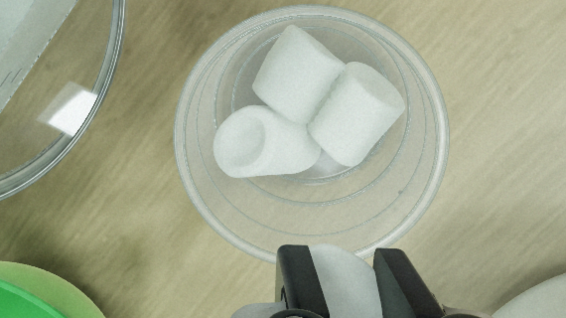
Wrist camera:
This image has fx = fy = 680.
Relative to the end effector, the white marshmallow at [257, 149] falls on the left.
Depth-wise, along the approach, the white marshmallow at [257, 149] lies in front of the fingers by 3.8 inches.
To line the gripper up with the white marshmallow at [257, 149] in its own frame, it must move 0.3 inches up.
